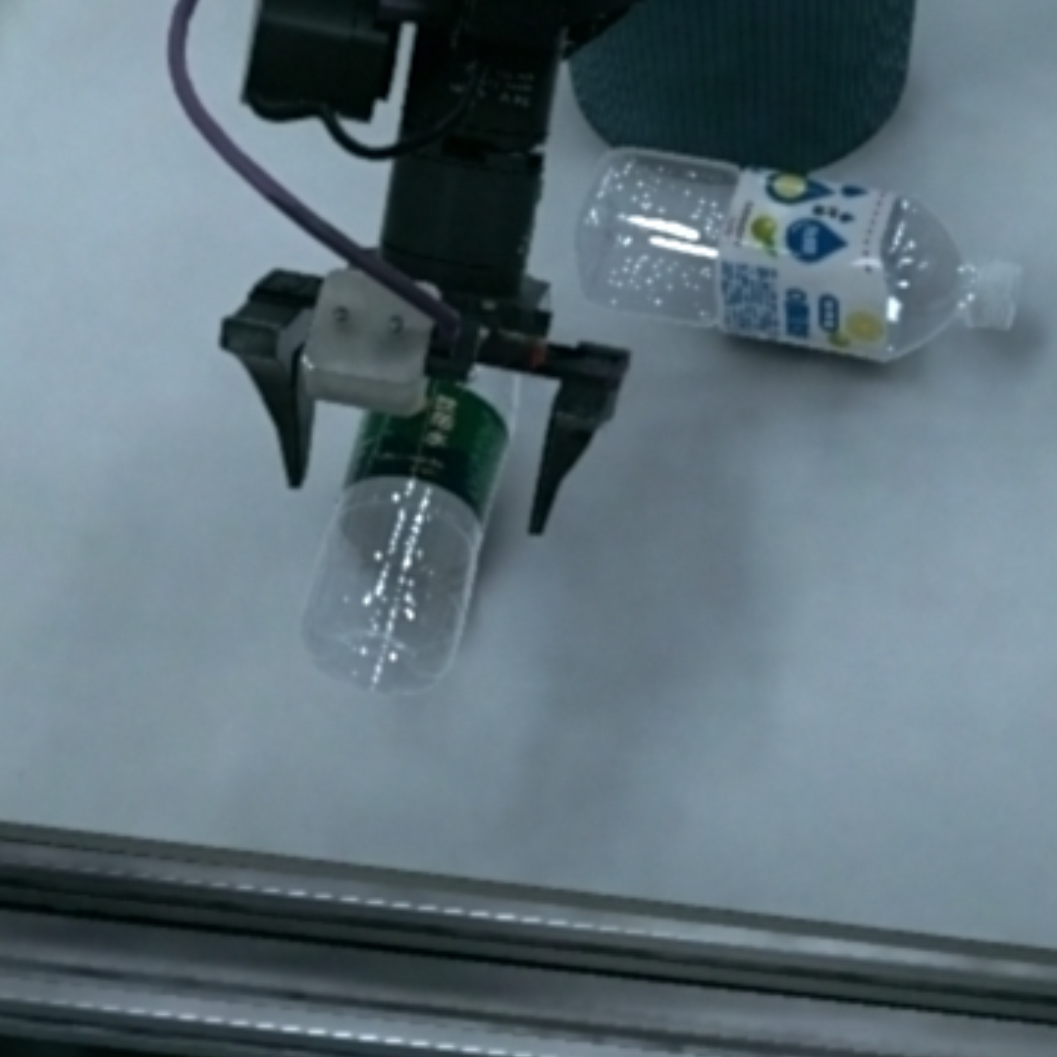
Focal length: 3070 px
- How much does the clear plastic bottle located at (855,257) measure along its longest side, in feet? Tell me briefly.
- About 0.6 feet.
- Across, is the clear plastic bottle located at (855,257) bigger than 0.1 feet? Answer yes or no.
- yes
